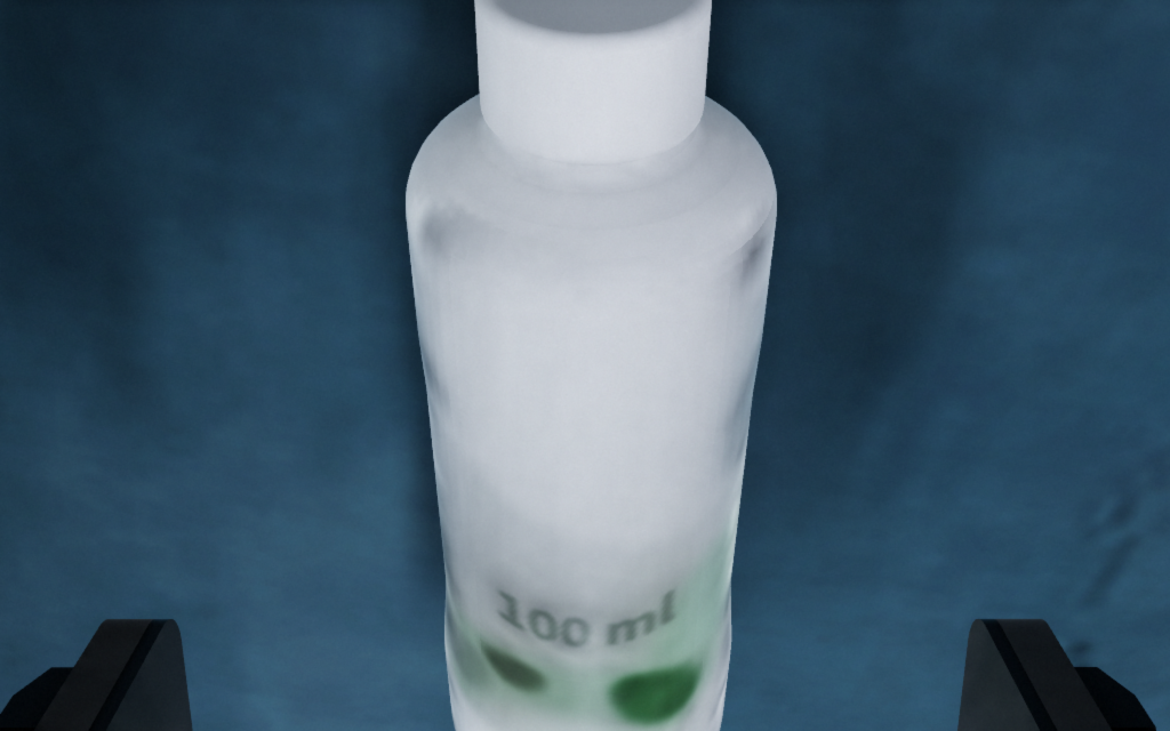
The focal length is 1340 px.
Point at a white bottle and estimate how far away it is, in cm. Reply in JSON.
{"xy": [576, 342], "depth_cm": 12.3}
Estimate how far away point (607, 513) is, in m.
0.139
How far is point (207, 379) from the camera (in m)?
0.178
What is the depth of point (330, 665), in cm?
22.0
